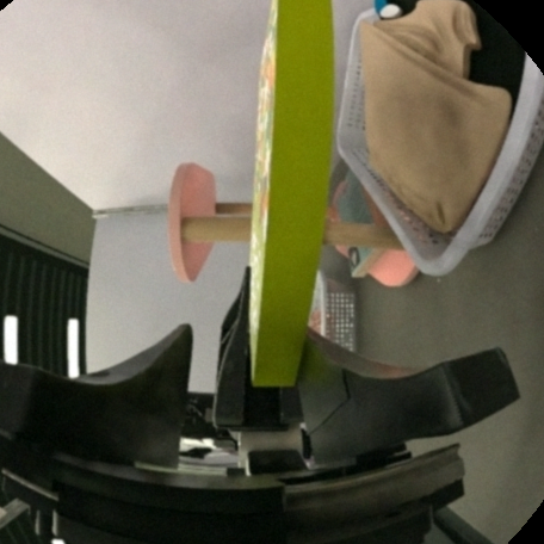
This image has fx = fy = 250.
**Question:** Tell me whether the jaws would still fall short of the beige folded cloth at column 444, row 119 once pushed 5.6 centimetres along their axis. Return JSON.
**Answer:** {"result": true}

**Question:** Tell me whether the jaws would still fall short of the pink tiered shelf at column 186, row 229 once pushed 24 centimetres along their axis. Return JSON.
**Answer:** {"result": false}

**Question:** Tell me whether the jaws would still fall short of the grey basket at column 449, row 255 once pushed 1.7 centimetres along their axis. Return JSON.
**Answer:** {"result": true}

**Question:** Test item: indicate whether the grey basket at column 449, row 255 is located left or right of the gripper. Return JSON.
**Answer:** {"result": "right"}

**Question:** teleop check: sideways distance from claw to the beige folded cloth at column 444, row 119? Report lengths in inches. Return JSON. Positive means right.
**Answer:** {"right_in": 6.8}

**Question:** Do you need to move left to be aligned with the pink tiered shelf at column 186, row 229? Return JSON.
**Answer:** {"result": true}

